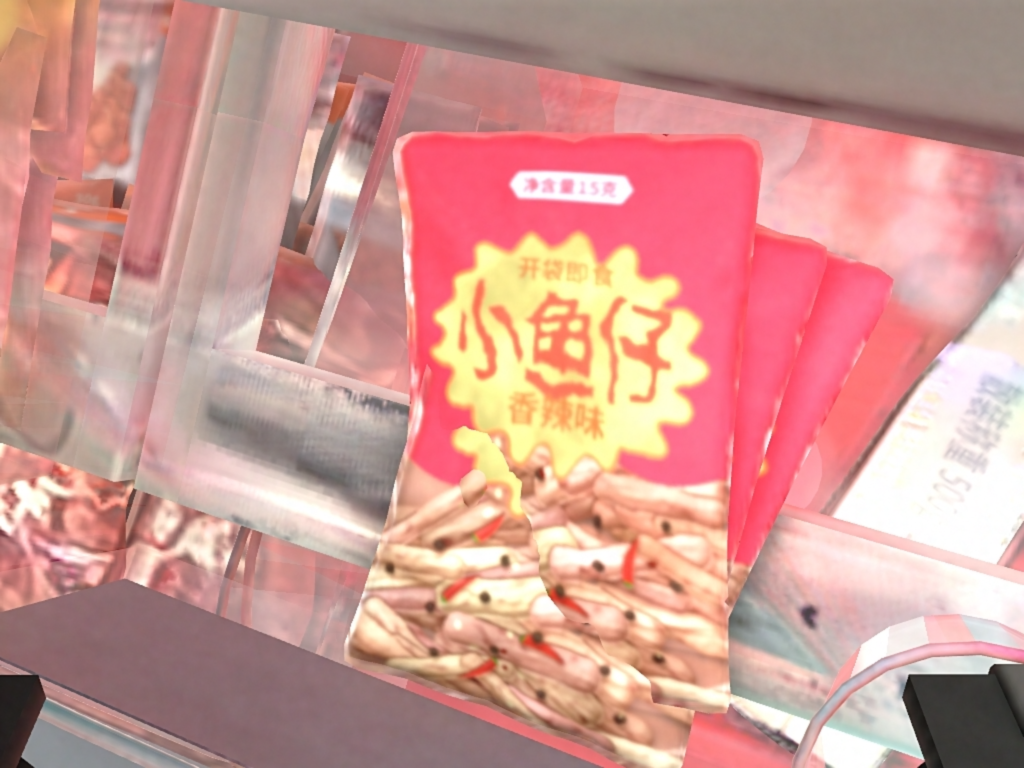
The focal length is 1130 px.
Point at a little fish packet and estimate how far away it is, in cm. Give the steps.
Position in the image: (635, 292)
Endpoints: (571, 619), (578, 133)
Span in pixels = √((578 − 571)² + (619 − 133)²) = 486 px
Actual span ≈ 10.1 cm
Distance from the camera = focal length × actual span / span in pixels = 1130 × 10.1 / 486 = 23.5 cm
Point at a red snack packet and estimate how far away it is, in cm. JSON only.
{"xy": [481, 644], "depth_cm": 24.3}
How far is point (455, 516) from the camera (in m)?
0.243
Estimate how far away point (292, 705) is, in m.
0.214
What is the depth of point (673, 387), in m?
0.223
